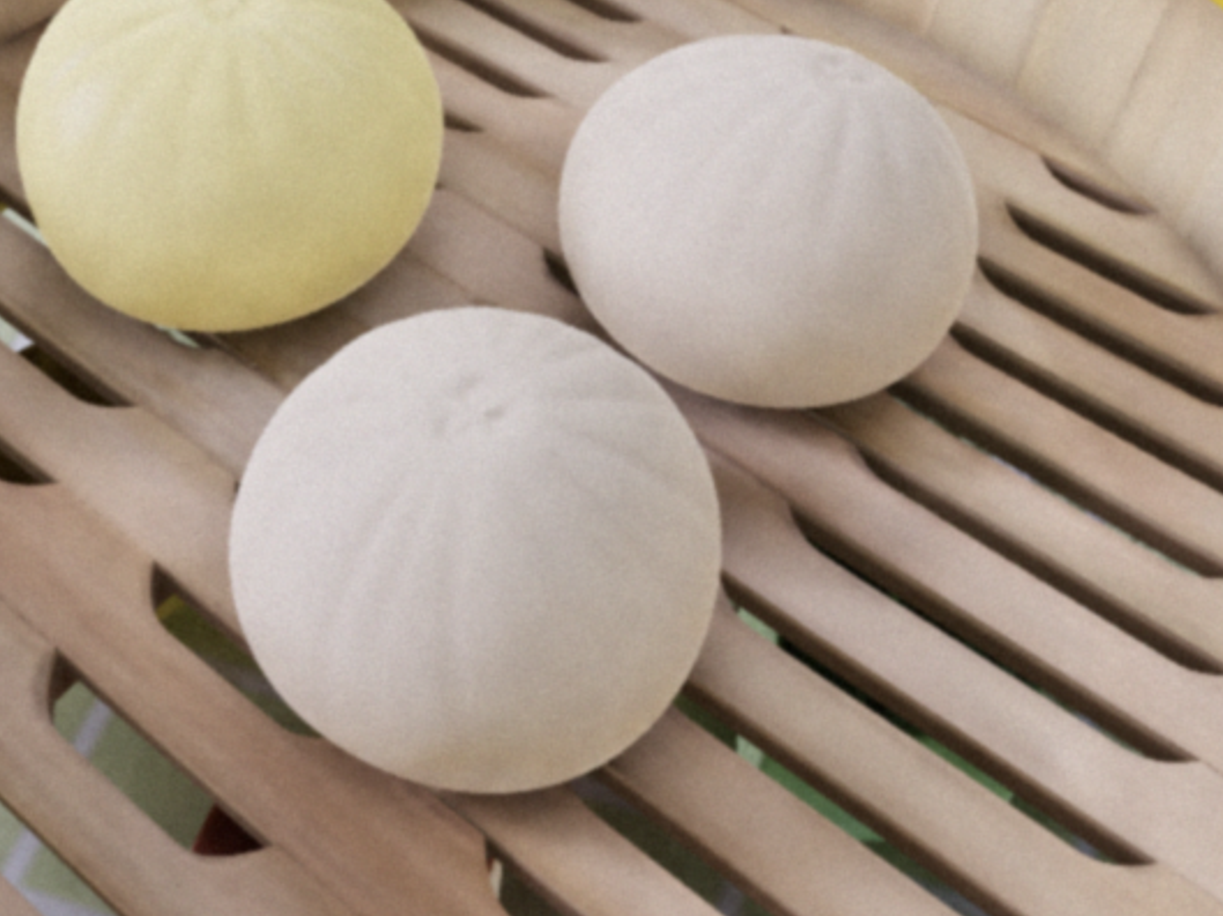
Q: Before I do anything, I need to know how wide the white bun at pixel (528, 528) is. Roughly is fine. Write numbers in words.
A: Two inches.
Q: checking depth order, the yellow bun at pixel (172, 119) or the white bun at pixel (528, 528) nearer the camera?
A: The white bun.
